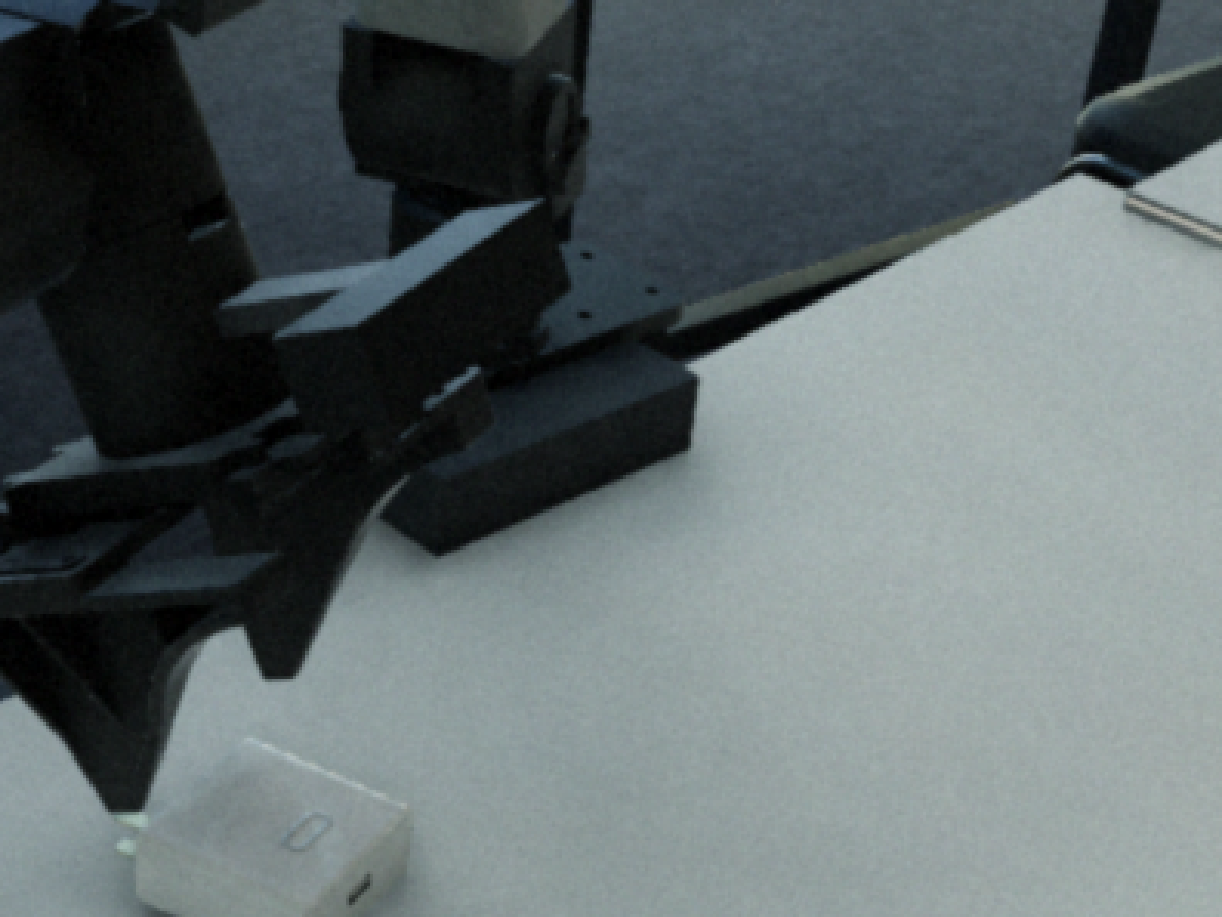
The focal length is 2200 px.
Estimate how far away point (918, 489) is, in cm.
92.5
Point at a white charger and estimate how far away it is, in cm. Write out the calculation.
Location: (223, 841)
Edge pixels: (170, 804), (379, 901)
Size in pixels = √((379 - 170)² + (901 - 804)²) = 230 px
Physical size ≈ 6.9 cm
Depth = focal length × physical size / size in pixels = 2200 × 6.9 / 230 = 66.0 cm
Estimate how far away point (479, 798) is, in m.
0.726
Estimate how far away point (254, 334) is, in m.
0.573
